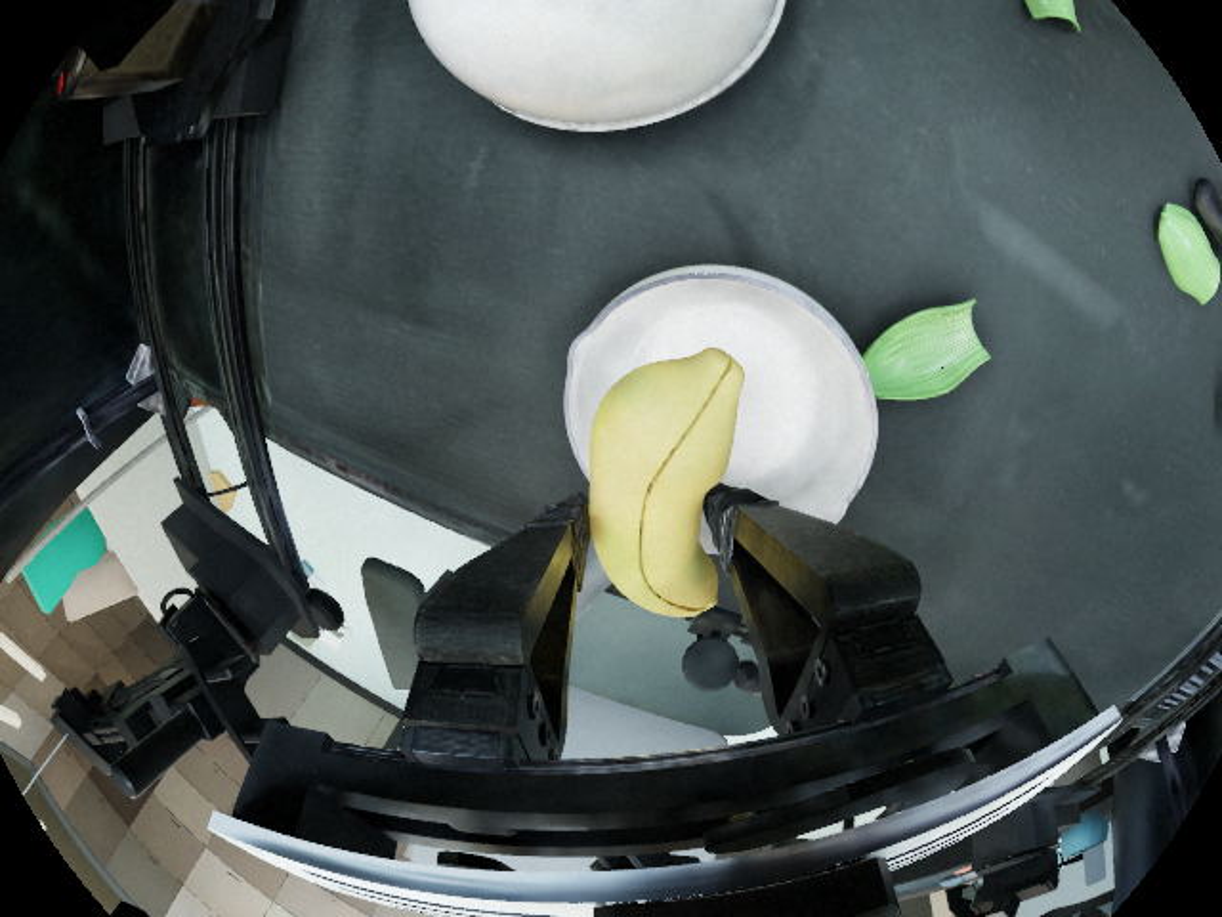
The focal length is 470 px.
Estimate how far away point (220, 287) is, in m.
0.207
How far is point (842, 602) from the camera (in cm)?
7.0
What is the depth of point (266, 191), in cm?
18.5
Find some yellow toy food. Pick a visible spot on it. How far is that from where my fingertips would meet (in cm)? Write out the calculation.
Where the fingertips would meet: pixel (645, 497), depth ≈ 14.9 cm
Yellow toy food: pixel (648, 461), depth ≈ 11.2 cm
Ahead = object depth - fingertip depth = 11.2 - 14.9 = -3.7 cm
Right of the fingertips ≈ -0.2 cm
Down from the fingertips ≈ -1.2 cm
Total distance = sqrt(ahead^2 + right^2 + down^2) = sqrt((-3.7)^2 + (-0.2)^2 + (-1.2)^2) = 3.9 cm
